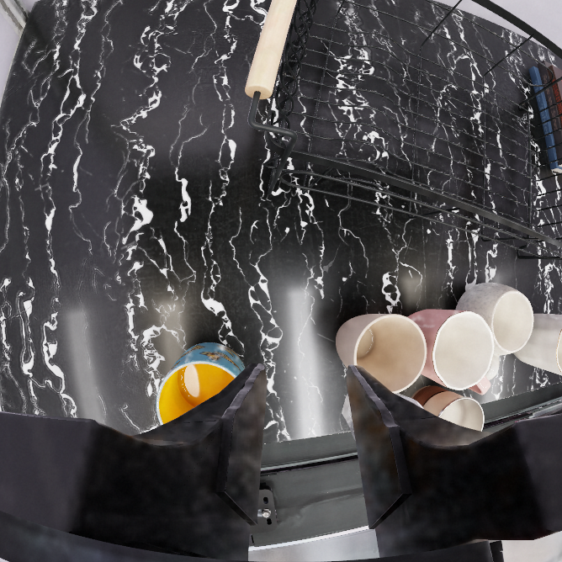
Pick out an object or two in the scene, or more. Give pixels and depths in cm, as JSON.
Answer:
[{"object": "cream cup", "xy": [549, 339], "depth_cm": 36.0}, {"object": "black wire dish rack", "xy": [270, 58], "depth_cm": 21.0}]

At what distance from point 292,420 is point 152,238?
27.6cm

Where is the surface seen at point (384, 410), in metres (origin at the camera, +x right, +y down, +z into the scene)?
(0.026, 0.033, 0.082)

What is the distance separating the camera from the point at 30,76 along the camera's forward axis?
37.3 cm

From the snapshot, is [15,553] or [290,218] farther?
[290,218]

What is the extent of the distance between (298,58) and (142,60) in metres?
0.226

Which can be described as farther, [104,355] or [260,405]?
[104,355]

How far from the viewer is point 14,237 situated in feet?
1.216

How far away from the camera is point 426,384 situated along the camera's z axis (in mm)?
439

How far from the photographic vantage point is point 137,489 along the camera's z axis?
0.121ft

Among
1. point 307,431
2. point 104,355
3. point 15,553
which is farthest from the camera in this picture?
point 307,431

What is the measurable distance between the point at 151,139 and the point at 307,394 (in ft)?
1.212

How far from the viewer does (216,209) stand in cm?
40.7

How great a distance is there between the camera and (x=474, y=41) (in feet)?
1.534

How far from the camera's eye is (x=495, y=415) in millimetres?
467

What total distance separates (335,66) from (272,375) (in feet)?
1.383

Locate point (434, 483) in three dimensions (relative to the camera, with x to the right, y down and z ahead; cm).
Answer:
(2.6, 3.4, 4.9)

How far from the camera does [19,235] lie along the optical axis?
37.2 cm
